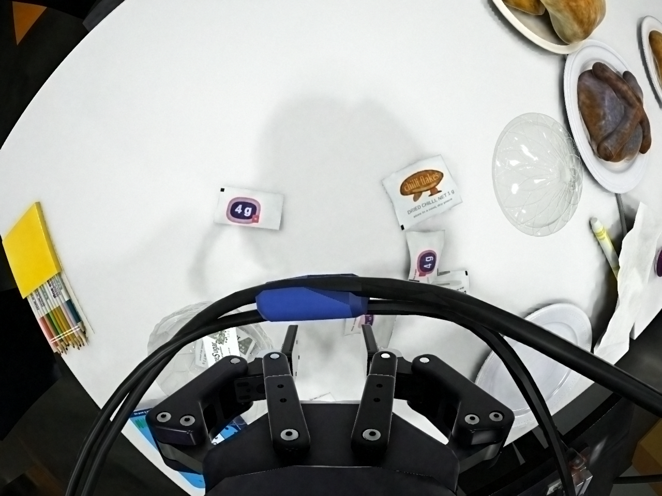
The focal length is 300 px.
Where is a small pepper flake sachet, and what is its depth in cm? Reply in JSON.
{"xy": [426, 191], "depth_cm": 25.2}
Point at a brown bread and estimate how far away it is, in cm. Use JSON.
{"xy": [600, 96], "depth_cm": 20.5}
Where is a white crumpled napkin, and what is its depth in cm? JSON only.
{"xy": [634, 266], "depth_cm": 25.7}
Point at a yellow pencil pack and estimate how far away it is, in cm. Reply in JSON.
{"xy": [21, 252], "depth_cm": 25.4}
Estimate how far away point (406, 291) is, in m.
0.07
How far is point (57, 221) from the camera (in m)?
0.26
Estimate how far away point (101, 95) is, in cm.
22.9
